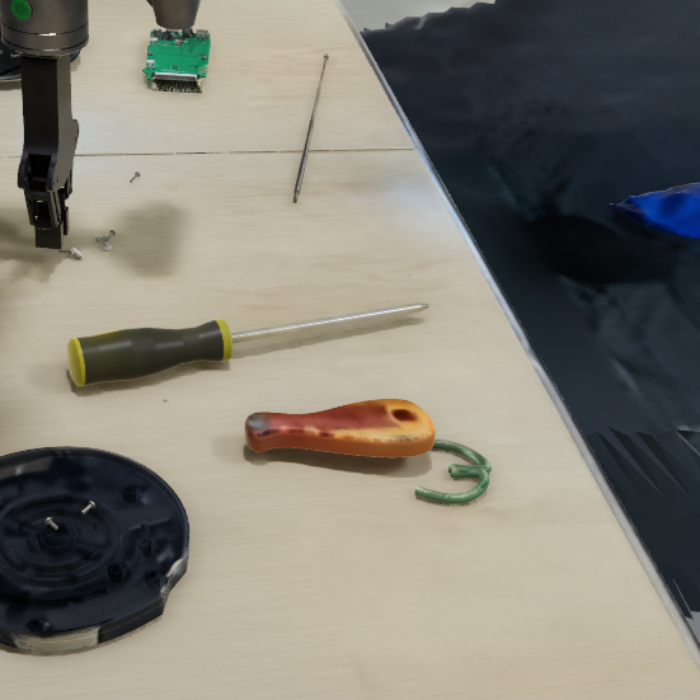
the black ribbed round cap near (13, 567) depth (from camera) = 70.7 centimeters
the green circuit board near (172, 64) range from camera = 125.1 centimeters
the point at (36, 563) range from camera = 70.4 centimeters
